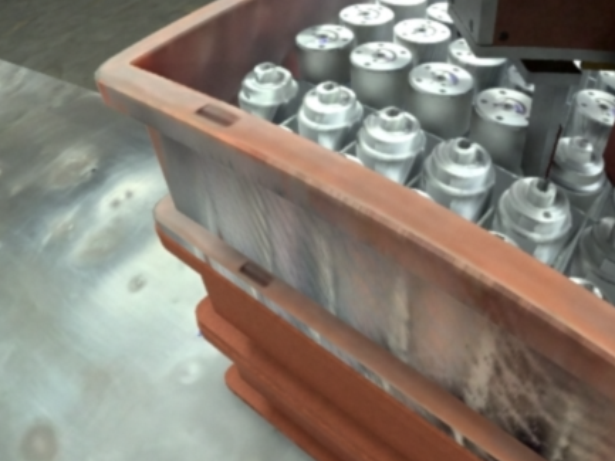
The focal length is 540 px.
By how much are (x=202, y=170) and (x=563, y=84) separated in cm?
18.6

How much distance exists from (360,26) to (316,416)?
11.09 inches

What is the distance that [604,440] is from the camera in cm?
18.4

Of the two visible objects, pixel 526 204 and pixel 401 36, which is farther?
pixel 401 36

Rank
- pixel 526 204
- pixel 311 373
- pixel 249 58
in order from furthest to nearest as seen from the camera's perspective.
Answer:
1. pixel 311 373
2. pixel 249 58
3. pixel 526 204

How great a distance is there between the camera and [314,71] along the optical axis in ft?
1.15

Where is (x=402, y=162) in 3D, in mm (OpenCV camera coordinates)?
(50, -37, 284)

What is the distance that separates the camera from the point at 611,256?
21.9 centimetres

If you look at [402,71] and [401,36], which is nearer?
[402,71]

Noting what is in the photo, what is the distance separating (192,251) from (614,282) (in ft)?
0.80

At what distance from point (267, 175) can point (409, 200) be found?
5.9 cm

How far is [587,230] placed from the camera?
0.791ft

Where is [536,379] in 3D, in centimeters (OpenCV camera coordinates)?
(9.1, 5.6, 19.6)

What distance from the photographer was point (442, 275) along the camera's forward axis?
0.17m

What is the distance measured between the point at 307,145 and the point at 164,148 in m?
0.13

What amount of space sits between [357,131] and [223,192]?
8.6 centimetres

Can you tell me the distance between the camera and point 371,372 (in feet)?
0.87

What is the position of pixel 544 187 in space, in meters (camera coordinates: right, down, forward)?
(0.112, -0.023, 0.243)

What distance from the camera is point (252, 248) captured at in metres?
0.31

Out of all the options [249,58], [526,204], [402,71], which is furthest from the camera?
[249,58]

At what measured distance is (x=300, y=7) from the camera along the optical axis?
0.36 meters

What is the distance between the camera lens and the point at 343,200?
19.0cm
